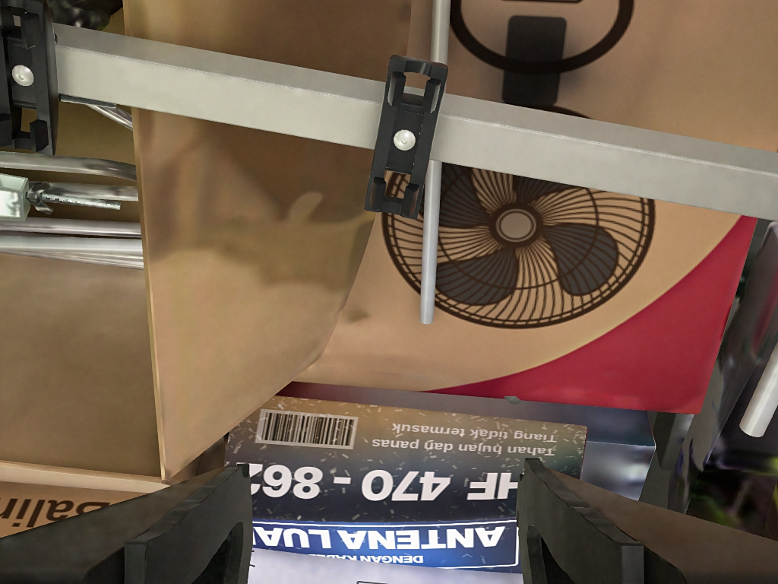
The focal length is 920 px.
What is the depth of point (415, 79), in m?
0.402
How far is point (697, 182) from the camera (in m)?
0.251
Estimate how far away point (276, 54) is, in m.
0.290
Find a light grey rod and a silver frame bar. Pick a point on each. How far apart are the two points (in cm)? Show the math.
Light grey rod: pixel (434, 185), depth ~ 42.5 cm
Silver frame bar: pixel (632, 153), depth ~ 24.8 cm
Difference across the image ~ 4.6 cm
Depth difference = 42.5 - 24.8 = 17.7 cm
Total distance = sqrt(difference across the image**2 + depth difference**2) = sqrt(4.6**2 + 17.7**2) = 18.3 cm
